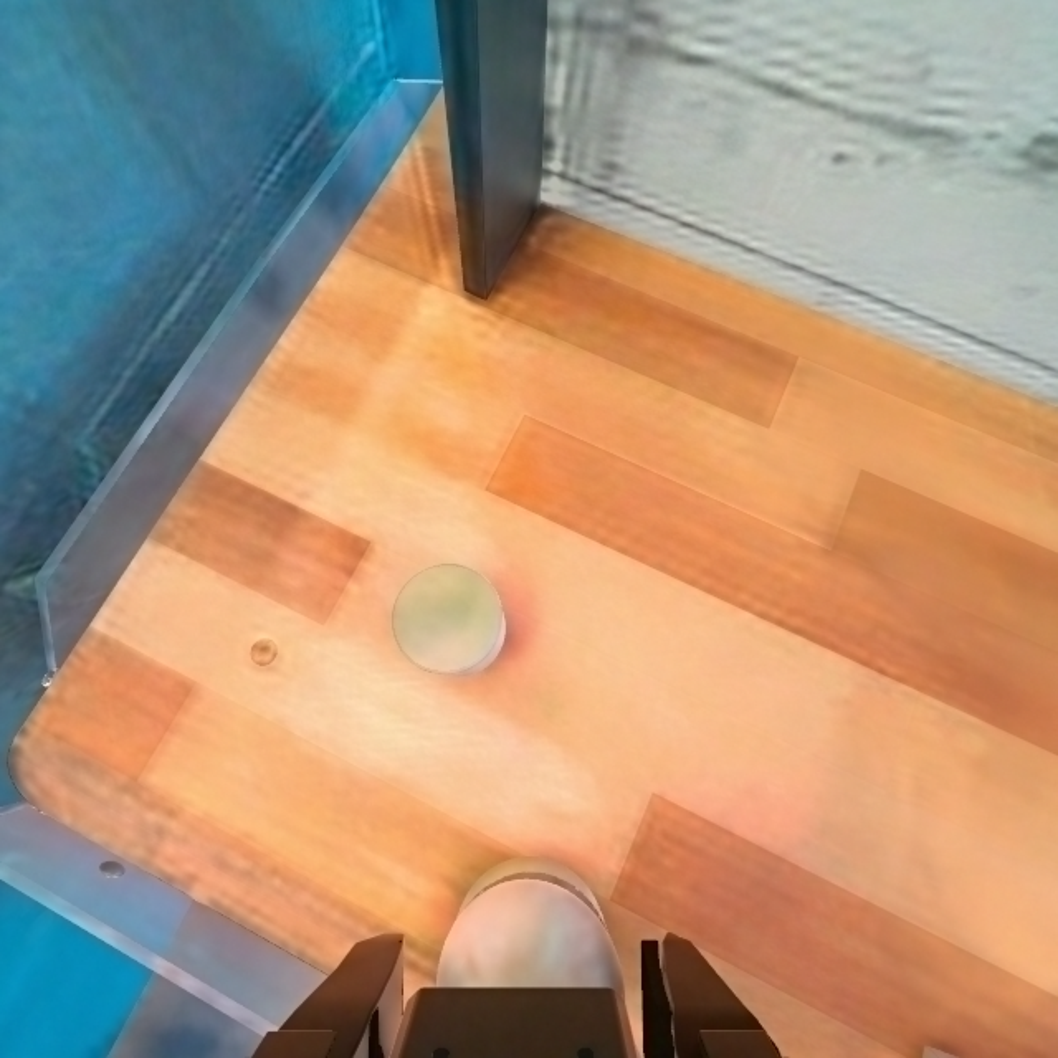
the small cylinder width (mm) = 29
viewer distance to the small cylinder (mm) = 159
